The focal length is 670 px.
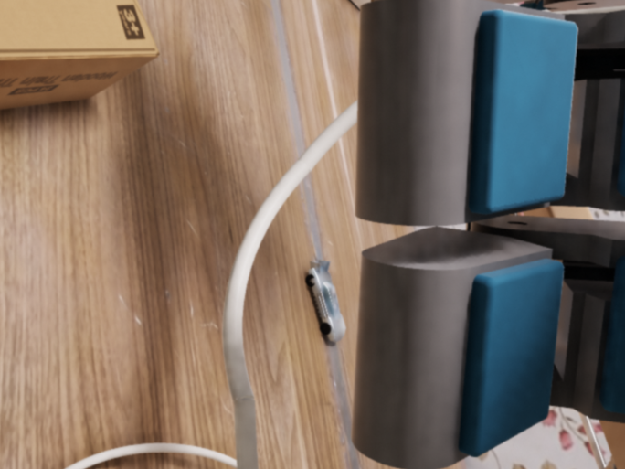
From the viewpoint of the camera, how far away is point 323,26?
834 mm

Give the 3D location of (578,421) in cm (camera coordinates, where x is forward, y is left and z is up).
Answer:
(76.0, -29.1, -20.4)

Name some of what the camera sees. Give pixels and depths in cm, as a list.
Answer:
- toy car (333, 329): 59.7 cm

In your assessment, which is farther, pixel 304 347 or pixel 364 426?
pixel 304 347

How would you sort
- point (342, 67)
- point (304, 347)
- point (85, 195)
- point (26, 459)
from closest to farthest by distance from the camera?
1. point (26, 459)
2. point (85, 195)
3. point (304, 347)
4. point (342, 67)

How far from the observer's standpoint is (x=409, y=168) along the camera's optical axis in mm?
74

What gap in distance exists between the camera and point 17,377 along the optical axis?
0.33 metres

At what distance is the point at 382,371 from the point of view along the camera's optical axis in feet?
0.26

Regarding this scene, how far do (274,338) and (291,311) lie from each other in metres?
0.04

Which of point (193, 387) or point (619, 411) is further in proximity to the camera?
point (193, 387)

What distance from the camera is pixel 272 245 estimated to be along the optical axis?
577 millimetres

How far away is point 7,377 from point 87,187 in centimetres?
13.1

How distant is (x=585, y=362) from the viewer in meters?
0.10

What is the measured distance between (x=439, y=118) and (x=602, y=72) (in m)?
0.04

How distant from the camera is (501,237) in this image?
3.91 inches

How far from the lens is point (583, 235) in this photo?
9.9cm

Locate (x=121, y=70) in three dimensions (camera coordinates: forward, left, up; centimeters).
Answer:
(40.1, 11.6, 10.0)

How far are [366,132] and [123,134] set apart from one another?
1.329ft
